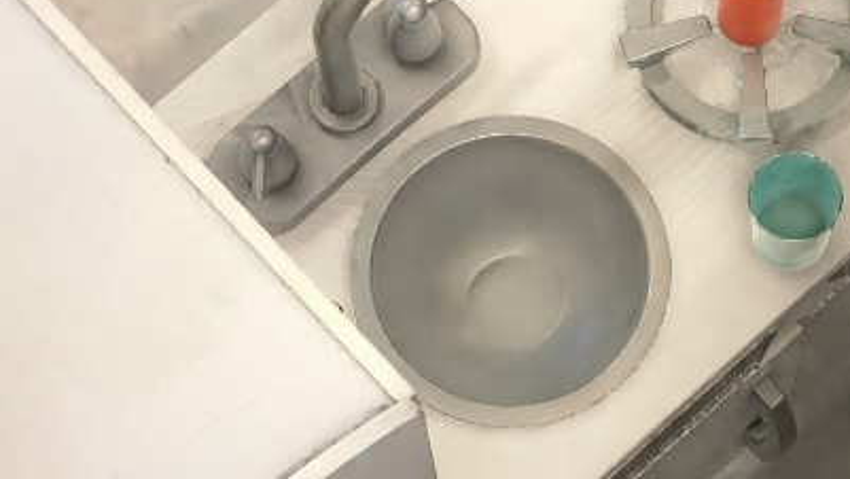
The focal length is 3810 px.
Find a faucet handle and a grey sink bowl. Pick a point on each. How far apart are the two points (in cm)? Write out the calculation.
Faucet handle: pixel (410, 30), depth ≈ 193.7 cm
Grey sink bowl: pixel (554, 272), depth ≈ 201.1 cm
Difference in the image plane ≈ 14.6 cm
Depth difference = 201.1 - 193.7 = 7.4 cm
Straight-line distance = √(difference in the image plane² + depth difference²) = √(14.6² + 7.4²) = 16.4 cm
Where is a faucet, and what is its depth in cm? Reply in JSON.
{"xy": [338, 34], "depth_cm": 184.6}
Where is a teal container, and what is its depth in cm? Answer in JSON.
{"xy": [789, 196], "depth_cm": 195.6}
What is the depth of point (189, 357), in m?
1.541
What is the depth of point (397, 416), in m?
1.518
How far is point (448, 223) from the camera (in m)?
2.002
